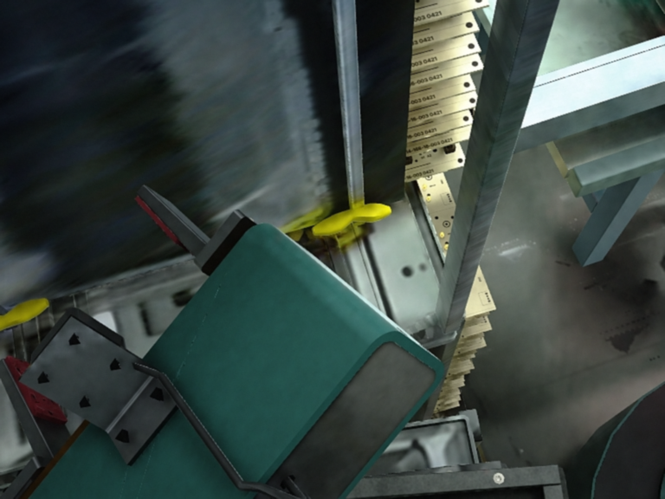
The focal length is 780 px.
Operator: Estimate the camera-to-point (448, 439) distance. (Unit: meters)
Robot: 0.548 metres
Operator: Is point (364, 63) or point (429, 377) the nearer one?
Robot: Point (429, 377)
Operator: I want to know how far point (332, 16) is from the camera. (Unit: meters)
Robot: 0.383 metres
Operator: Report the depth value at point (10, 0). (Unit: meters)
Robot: 0.319 metres
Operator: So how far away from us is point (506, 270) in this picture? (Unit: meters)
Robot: 1.356 metres
